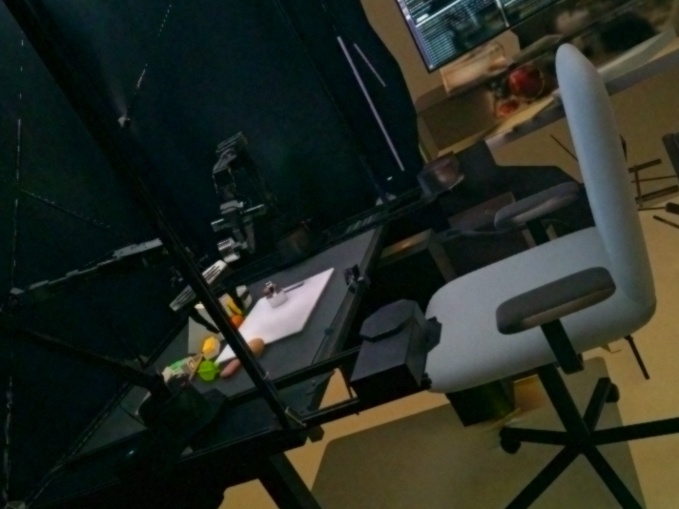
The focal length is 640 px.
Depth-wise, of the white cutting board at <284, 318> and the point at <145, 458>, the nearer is the point at <145, 458>.
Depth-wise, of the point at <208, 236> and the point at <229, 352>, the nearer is the point at <229, 352>.
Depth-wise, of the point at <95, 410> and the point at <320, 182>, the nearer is the point at <95, 410>.
